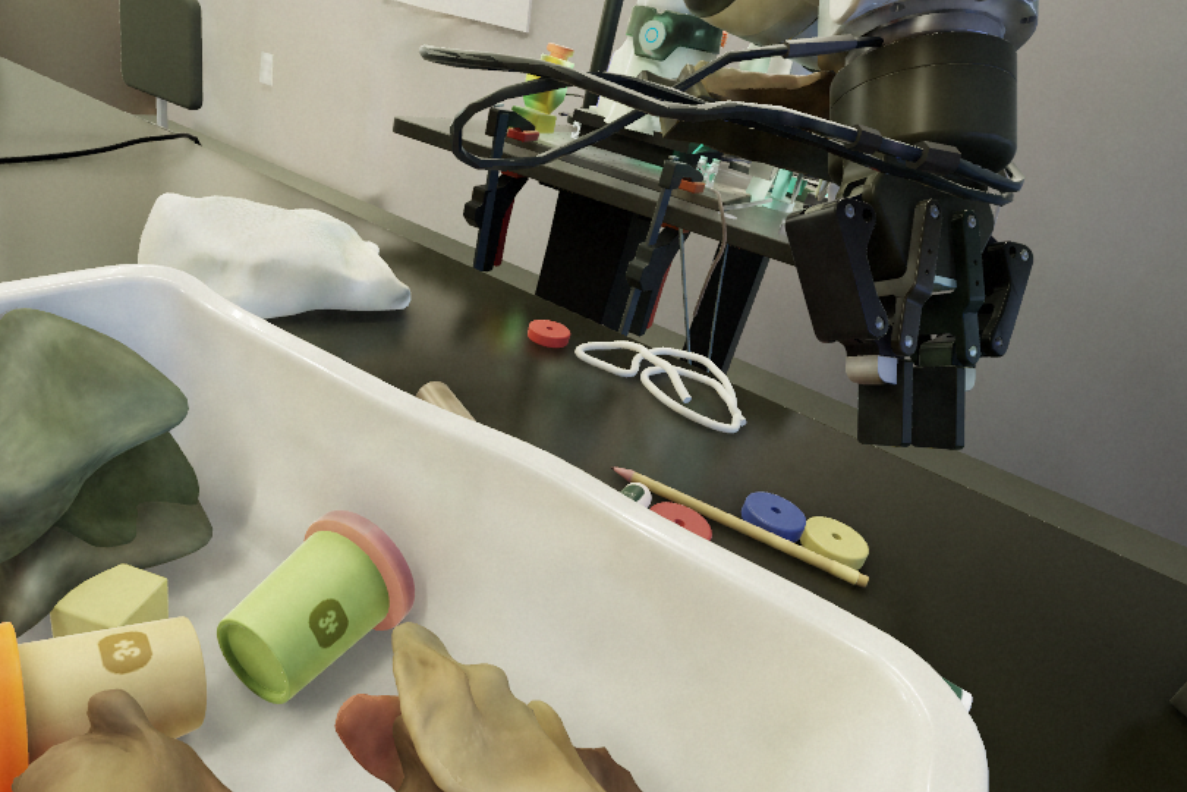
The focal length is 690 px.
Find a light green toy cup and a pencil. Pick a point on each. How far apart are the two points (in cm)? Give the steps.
Light green toy cup: at (330, 606), depth ≈ 25.0 cm
Pencil: at (752, 530), depth ≈ 40.2 cm
Offset in the image plane ≈ 20.5 cm
Depth offset = 40.2 - 25.0 = 15.2 cm
Distance = √(offset in the image plane² + depth offset²) = √(20.5² + 15.2²) = 25.5 cm
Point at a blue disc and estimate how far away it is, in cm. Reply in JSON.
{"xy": [762, 506], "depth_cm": 41.8}
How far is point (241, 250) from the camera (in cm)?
51.1
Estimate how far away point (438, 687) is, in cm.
17.3
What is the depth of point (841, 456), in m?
0.520
